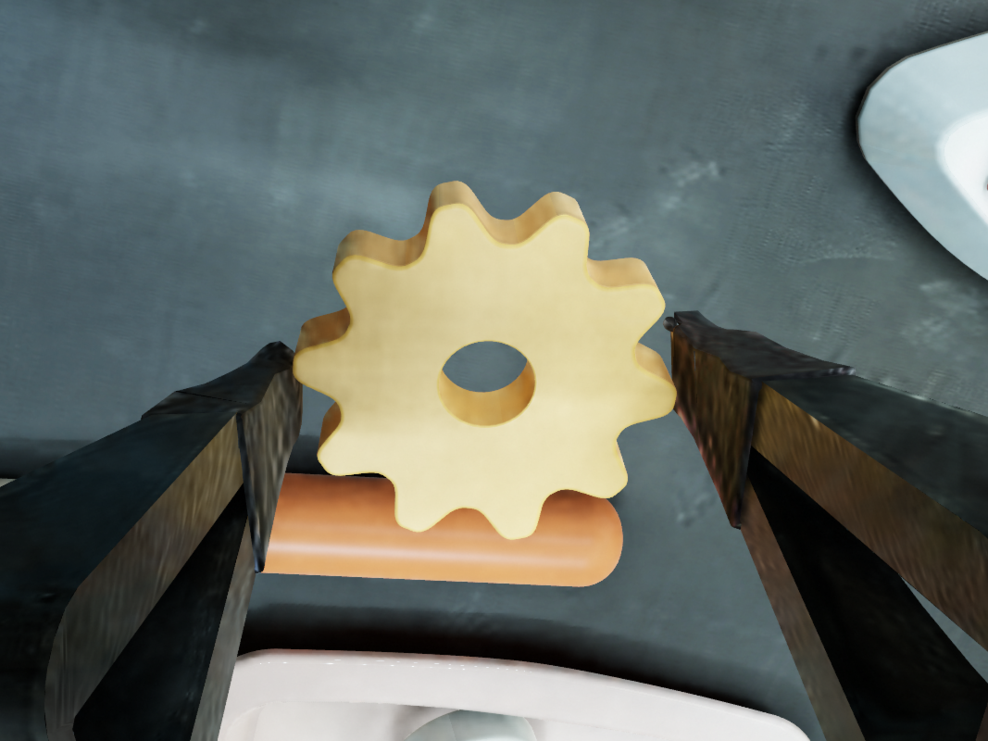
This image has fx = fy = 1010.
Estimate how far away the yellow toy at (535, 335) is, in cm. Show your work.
Physical size ≈ 5.2 cm
Endpoints: (319, 437), (653, 280)
Size in the image = √((653 - 319)² + (437 - 280)²) = 369 px
Distance from the camera = focal length · physical size / size in the image = 1010 · 5.2 / 369 = 14.2 cm
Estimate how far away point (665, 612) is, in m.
0.24
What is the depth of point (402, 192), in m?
0.20
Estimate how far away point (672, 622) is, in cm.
24.0
